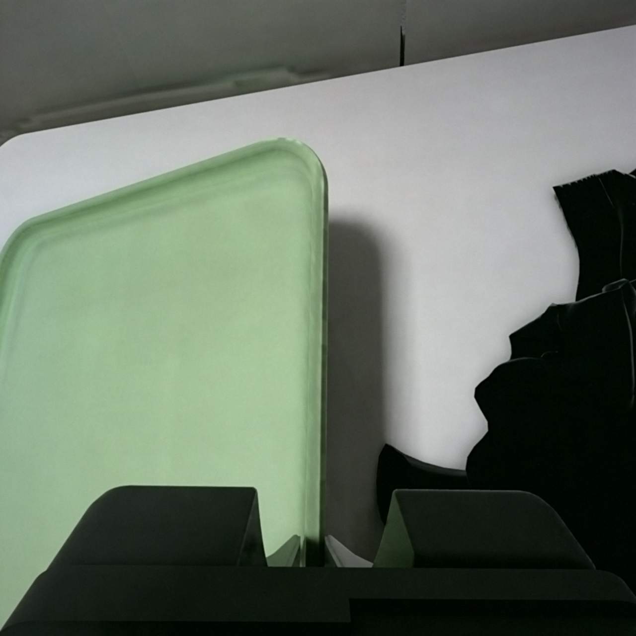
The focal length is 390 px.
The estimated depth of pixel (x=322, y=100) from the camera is 28 centimeters.
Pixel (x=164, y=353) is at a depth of 21 centimeters.
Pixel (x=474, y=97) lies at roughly 26 centimeters from the camera.
